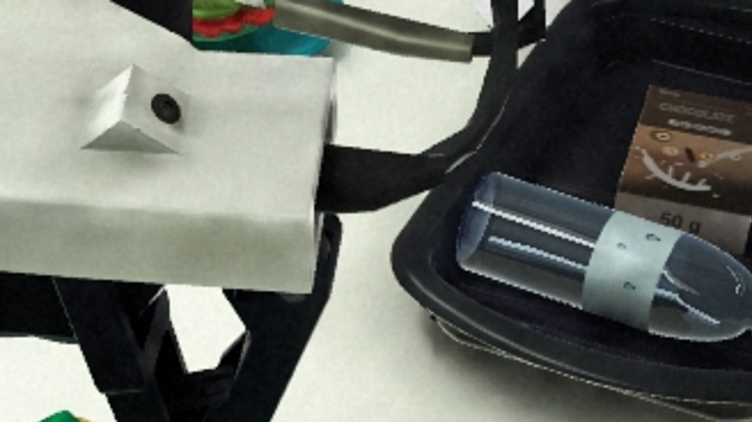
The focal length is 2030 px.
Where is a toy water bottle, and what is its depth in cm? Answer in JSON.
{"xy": [510, 216], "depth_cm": 69.9}
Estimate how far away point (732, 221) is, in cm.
72.8
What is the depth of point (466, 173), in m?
0.73
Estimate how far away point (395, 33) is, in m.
0.40
